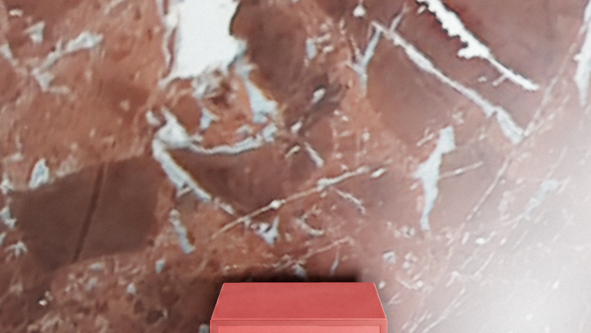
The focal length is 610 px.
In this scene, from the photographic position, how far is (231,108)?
0.13 meters

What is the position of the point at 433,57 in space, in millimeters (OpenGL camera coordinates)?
(28, 22, -125)

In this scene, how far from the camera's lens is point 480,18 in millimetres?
123

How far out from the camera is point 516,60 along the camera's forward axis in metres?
0.12

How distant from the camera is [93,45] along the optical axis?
125 millimetres

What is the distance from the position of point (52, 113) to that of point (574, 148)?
0.11 meters

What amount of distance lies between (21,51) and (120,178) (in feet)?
0.11

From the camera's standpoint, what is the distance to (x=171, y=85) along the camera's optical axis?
0.414ft

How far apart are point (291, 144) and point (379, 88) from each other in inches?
0.86

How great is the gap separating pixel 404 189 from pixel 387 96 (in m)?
0.02

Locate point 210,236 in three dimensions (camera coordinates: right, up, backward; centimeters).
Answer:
(-1.8, -1.5, -13.1)

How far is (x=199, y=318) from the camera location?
13.4 centimetres

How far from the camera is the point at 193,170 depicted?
0.423 ft

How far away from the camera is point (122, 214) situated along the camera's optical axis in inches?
5.14

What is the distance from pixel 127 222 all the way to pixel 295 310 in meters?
0.04

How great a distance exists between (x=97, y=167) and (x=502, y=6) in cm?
9.0

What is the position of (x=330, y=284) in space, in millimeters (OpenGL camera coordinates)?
(7, -24, -126)

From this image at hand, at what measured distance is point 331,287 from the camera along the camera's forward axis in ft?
0.41
